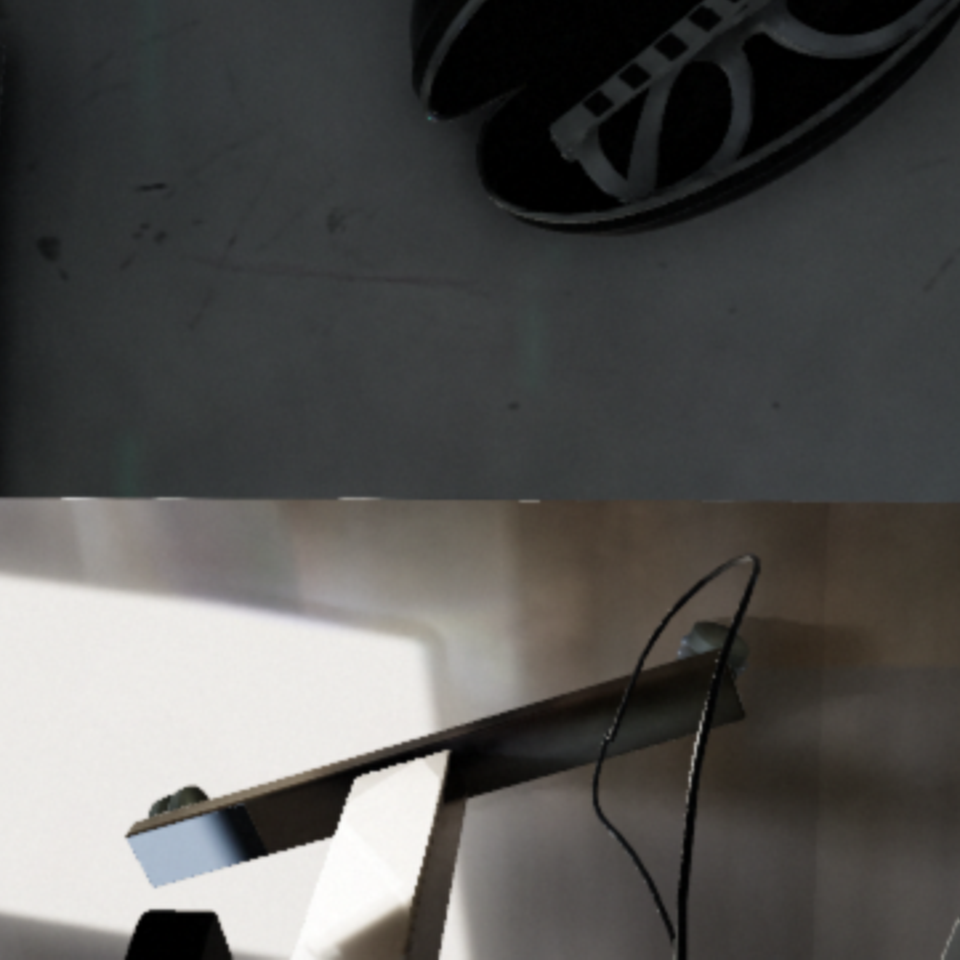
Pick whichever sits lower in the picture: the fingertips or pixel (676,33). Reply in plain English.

The fingertips are lower in the picture.

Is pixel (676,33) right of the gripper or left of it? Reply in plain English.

From what I can see, right.

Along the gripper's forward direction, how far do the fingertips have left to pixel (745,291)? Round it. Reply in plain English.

0.23 metres forward.

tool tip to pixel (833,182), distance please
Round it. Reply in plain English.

Roughly 0.25 metres.

